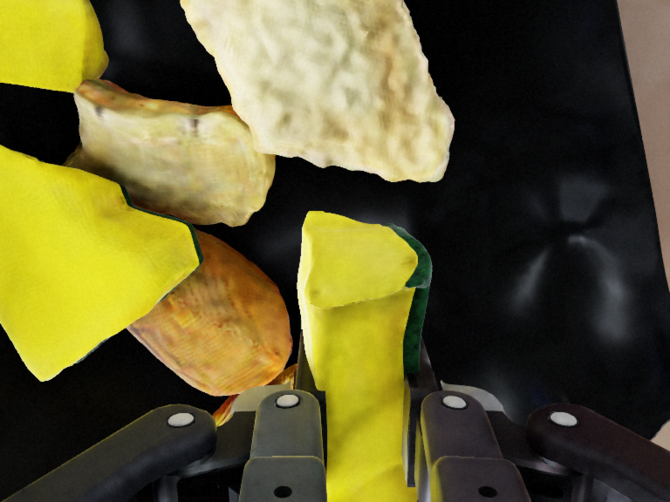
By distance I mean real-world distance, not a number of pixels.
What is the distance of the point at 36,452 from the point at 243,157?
0.415ft

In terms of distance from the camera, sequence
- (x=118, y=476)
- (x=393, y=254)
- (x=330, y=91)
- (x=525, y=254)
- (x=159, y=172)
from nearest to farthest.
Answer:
(x=118, y=476), (x=393, y=254), (x=330, y=91), (x=159, y=172), (x=525, y=254)

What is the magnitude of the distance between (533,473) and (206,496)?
2.19 inches

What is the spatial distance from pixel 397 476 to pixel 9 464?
14.1cm

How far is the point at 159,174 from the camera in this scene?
0.188 meters

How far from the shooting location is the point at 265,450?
9.5cm

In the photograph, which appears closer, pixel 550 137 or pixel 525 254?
pixel 550 137

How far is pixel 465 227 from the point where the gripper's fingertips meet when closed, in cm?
7.2

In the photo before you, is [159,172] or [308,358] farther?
[159,172]

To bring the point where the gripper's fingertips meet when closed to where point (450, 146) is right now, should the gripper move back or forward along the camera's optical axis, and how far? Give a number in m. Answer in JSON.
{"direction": "forward", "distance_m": 0.036}

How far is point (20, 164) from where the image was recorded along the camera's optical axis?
0.174 metres

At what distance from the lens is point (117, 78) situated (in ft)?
0.662

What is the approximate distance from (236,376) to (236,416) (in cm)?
8.6

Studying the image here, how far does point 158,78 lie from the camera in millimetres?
198

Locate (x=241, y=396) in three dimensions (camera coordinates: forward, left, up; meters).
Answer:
(0.123, 0.020, -0.030)

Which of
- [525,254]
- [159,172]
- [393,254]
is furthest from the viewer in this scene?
[525,254]

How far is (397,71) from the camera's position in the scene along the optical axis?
0.160 metres

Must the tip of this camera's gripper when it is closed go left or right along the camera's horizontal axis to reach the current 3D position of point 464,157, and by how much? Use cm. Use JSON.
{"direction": "right", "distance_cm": 3.6}

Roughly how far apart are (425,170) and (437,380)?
97mm

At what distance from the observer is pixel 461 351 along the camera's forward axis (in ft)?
0.739

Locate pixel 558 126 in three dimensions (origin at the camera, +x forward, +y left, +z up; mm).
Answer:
(187, -71, 39)

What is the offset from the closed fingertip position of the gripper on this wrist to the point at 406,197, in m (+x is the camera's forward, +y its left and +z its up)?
(0.042, -0.018, 0.046)

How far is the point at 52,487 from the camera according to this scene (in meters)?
0.086

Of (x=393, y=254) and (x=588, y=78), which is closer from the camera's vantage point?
(x=393, y=254)

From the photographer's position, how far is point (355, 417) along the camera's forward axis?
0.401ft

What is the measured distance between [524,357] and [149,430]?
161mm

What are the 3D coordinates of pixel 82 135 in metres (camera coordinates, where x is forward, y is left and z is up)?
(0.181, 0.077, 0.035)
